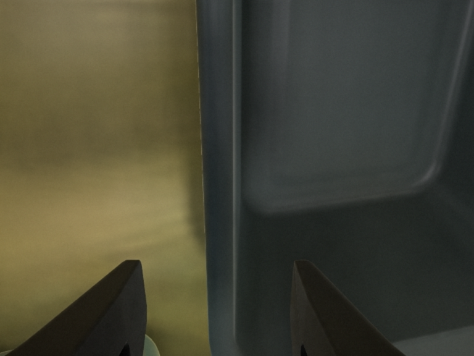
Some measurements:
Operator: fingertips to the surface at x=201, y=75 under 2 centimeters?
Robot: No.
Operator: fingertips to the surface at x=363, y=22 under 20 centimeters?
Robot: Yes.
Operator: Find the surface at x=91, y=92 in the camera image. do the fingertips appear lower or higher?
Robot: Lower.
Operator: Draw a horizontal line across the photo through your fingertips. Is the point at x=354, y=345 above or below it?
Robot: Below.
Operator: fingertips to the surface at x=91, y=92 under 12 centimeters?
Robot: Yes.
